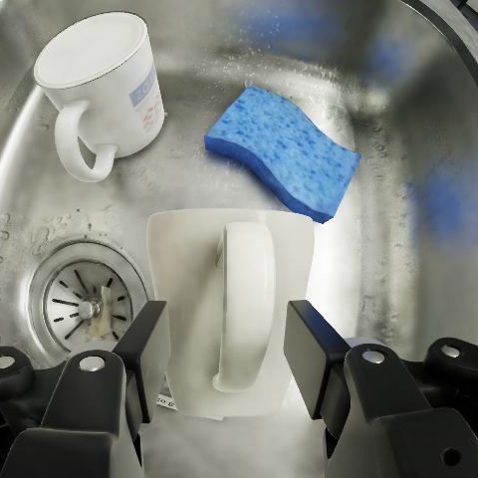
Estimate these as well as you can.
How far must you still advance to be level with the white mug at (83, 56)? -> 49 millimetres.
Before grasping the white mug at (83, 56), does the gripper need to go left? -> Yes.
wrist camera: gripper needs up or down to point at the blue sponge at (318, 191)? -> Up.
